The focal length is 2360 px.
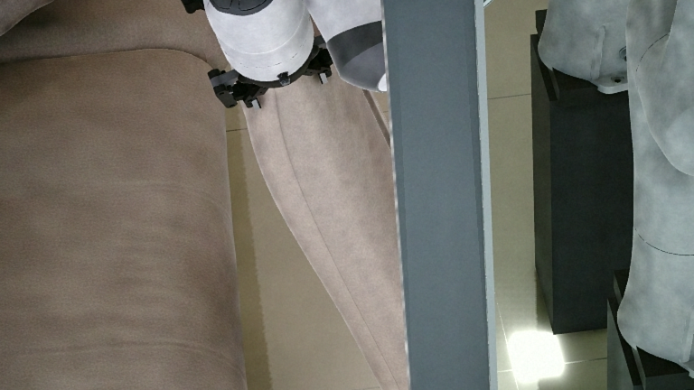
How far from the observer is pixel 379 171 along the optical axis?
246.6 centimetres

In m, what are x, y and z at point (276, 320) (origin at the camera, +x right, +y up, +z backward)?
(-0.096, -0.169, -3.188)

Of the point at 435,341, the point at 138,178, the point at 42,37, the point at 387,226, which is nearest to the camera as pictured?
the point at 435,341

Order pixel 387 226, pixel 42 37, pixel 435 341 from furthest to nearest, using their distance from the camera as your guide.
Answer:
pixel 42 37 → pixel 387 226 → pixel 435 341

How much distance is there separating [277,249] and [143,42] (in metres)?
0.417

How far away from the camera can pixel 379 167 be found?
8.103 ft

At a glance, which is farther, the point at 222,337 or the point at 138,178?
the point at 138,178

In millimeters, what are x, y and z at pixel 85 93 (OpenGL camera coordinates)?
(-328, 127, -2952)

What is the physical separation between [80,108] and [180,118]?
0.408ft

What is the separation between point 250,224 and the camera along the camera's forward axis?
10.974 feet

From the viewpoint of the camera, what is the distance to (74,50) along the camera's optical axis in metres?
3.027

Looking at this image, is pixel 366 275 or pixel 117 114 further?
pixel 117 114

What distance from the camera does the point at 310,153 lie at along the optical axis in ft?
7.851

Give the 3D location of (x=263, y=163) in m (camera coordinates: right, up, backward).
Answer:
(-0.086, 0.032, -2.425)

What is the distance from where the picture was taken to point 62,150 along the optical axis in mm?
2866

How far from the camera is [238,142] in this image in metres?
3.491

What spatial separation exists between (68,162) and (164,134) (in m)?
0.127

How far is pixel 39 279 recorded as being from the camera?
268.3 centimetres

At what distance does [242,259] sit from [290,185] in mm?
877

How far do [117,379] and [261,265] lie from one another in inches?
29.03

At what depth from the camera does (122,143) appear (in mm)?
2876

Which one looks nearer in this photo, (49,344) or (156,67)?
(49,344)

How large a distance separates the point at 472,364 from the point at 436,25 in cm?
24.1
